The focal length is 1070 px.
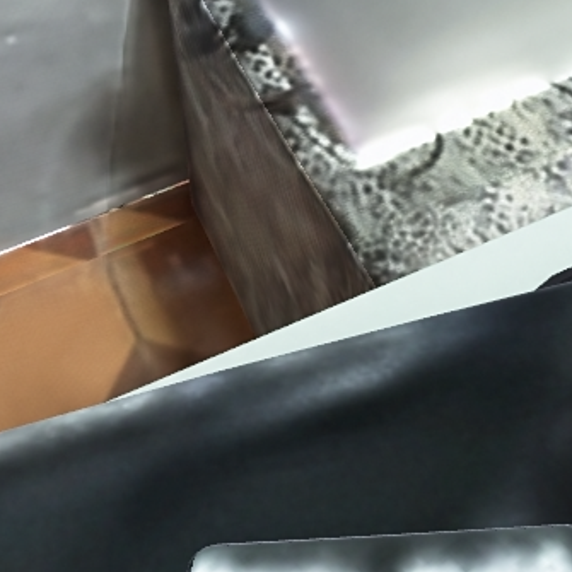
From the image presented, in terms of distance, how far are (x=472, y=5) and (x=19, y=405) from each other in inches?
24.59

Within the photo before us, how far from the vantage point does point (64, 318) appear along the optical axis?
1190 millimetres

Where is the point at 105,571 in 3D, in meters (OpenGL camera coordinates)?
(-0.030, -0.047, -0.177)

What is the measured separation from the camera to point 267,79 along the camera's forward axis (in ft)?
2.591

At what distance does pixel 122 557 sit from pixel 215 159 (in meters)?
0.825

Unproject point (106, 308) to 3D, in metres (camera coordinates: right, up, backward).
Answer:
(-0.195, -0.025, -1.194)

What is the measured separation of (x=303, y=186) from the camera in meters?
0.752

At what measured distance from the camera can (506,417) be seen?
187 mm

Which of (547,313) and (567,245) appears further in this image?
(567,245)

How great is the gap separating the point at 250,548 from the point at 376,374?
60 millimetres

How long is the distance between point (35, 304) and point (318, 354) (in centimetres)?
104.1

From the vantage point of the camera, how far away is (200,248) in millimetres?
1231

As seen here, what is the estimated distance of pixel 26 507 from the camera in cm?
18.5

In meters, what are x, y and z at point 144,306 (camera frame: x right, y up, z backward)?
(-0.154, -0.023, -1.192)

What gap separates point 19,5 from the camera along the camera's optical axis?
3.084 ft

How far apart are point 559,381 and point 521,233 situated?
8.3cm

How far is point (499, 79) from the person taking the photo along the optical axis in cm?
76.5

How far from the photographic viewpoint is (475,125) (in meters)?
0.745

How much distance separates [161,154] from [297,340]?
0.926m
